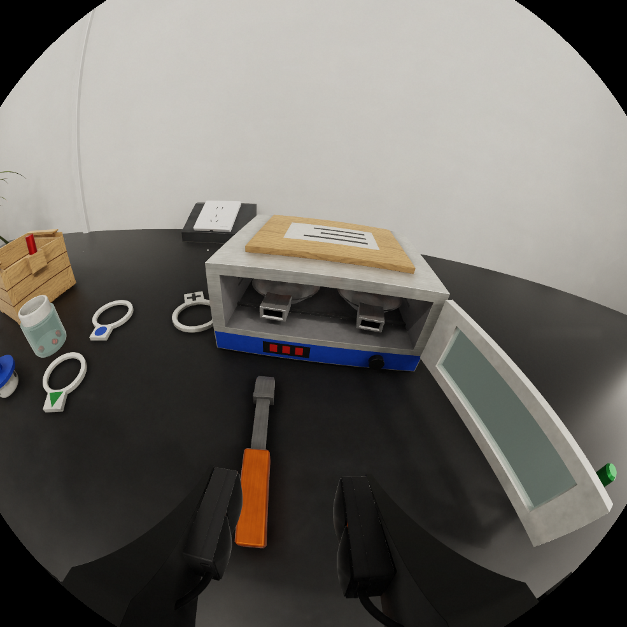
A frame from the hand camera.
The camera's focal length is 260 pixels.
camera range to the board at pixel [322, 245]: 0.22 metres
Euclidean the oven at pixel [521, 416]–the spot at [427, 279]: 0.13 metres
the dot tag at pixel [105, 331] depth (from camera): 0.23 metres
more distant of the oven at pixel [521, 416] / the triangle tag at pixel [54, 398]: The triangle tag
